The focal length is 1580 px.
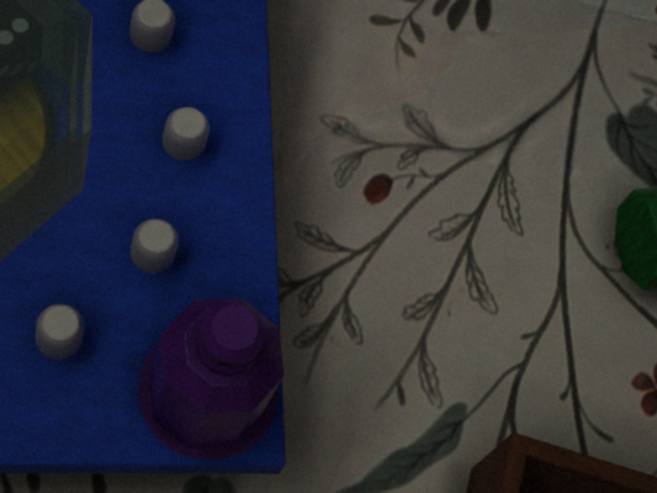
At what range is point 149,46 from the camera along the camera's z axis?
336mm

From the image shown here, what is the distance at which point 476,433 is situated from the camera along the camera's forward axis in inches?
13.90

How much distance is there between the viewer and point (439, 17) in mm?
392

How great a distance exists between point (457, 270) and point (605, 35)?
0.259 feet

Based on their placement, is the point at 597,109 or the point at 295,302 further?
the point at 597,109

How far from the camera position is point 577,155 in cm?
38.5

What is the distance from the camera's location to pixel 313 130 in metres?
0.37

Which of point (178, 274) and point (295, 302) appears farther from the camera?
point (295, 302)

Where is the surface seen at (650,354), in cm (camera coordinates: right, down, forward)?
(7.5, 2.5, 36.9)

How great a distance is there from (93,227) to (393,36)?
4.10 inches

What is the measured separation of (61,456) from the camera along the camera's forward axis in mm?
302

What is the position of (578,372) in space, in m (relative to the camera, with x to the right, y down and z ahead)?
(0.058, 0.029, 0.364)

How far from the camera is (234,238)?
1.070 ft

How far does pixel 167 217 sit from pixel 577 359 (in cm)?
10.4

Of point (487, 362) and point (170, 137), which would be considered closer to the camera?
point (170, 137)

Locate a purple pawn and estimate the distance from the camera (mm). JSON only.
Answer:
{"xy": [194, 377], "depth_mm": 283}

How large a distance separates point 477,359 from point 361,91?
0.233ft

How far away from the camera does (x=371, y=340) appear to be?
0.36 metres
